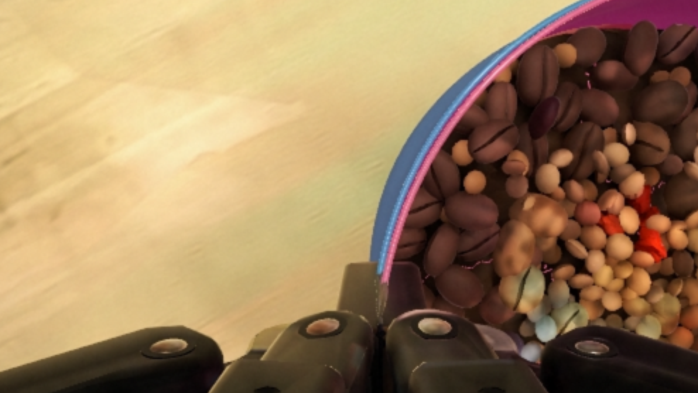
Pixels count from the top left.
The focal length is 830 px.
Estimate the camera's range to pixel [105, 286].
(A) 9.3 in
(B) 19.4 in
A
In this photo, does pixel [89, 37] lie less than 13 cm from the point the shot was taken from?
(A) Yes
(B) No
B
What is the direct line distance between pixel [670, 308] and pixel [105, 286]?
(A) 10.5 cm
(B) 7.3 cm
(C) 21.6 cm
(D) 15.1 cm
D
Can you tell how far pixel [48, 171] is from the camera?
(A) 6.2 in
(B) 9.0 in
B
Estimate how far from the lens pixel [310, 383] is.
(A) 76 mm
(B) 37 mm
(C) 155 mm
A
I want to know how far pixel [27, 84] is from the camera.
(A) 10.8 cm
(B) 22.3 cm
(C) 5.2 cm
B
